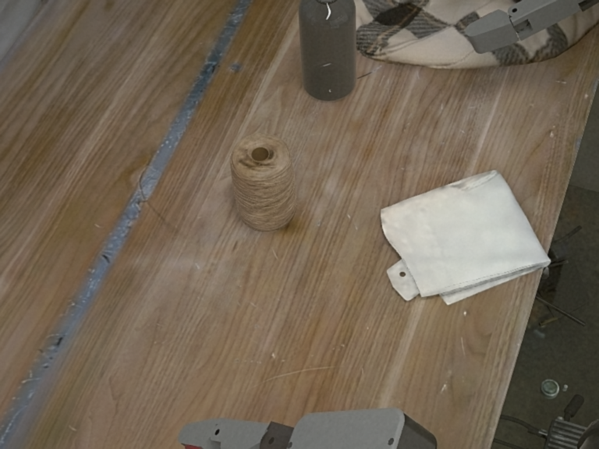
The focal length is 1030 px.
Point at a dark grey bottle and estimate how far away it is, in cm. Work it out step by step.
Position in the image: (324, 72)
Endpoints: (300, 50), (356, 50)
Size in pixels = 356 - 300 = 56 px
Physical size ~ 6.7 cm
Distance = focal length * physical size / size in pixels = 1030 * 6.7 / 56 = 123.2 cm
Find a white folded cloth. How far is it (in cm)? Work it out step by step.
Position in the image: (474, 258)
Endpoints: (390, 266), (524, 213)
Size in pixels = sqrt((524 - 390)**2 + (266 - 213)**2) = 144 px
Physical size ~ 16.5 cm
Distance = focal length * physical size / size in pixels = 1030 * 16.5 / 144 = 118.0 cm
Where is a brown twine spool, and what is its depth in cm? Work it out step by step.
Position in the image: (266, 160)
Endpoints: (233, 185), (294, 179)
Size in pixels = sqrt((294 - 233)**2 + (185 - 179)**2) = 61 px
Physical size ~ 6.8 cm
Distance = focal length * physical size / size in pixels = 1030 * 6.8 / 61 = 114.8 cm
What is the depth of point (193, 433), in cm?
88.9
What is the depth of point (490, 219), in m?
1.168
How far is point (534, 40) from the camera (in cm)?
131.9
